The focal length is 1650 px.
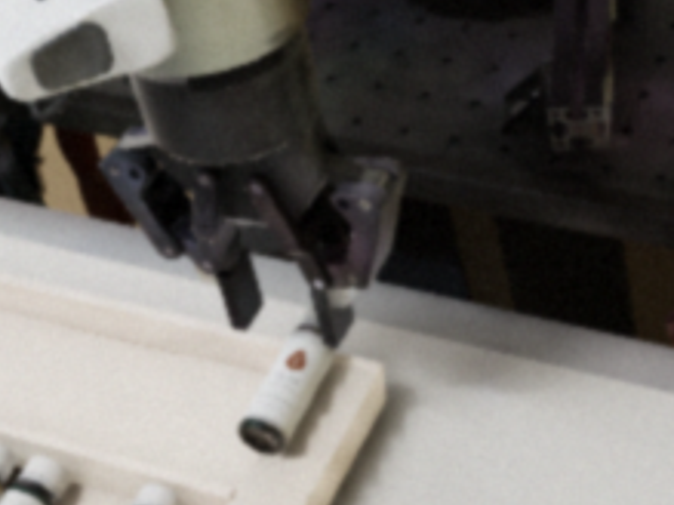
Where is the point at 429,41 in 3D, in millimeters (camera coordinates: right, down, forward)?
(54, -124, 972)

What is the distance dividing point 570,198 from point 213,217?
22.6 cm

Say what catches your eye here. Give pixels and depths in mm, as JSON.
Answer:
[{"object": "white vial", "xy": [266, 426], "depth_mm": 777}]

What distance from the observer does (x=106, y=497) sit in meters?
0.832

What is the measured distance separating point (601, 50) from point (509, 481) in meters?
0.251

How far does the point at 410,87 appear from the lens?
0.948m

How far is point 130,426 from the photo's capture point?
85.9cm

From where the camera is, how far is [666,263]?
1515 millimetres

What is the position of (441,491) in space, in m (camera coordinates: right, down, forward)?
(0.050, 0.115, 0.793)

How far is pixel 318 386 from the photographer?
81.7 cm

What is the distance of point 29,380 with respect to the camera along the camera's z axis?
2.943ft

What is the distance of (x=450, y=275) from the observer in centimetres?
105.8

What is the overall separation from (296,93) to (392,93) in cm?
26.5

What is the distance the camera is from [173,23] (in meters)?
0.640

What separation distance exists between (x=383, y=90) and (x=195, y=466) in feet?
0.820
